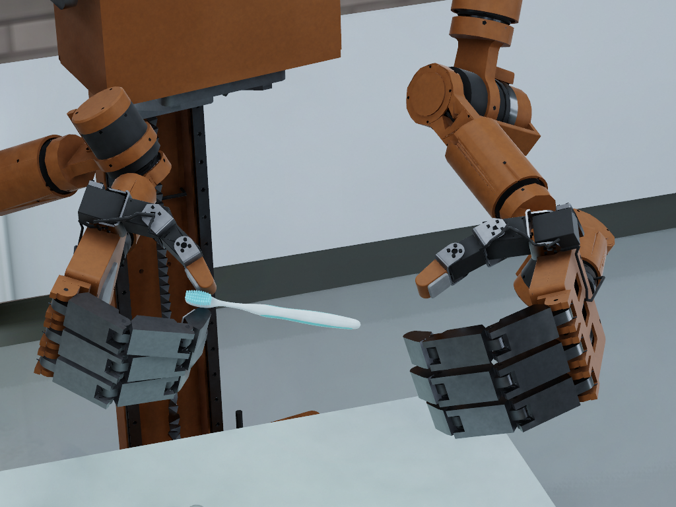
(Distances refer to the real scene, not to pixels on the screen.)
The vector from the point at 388,502 to the point at 148,89 has a length of 0.55 m.
Looking through the camera, the point at 148,89 is about 2.57 m away.
In this image, the depth of the point at 388,502 is roughly 2.40 m.
The range from the camera to the point at 156,234 is 2.26 m.
The range from the camera to the point at 583,290 is 2.25 m.
The image puts the point at 384,486 at a depth of 2.43 m.
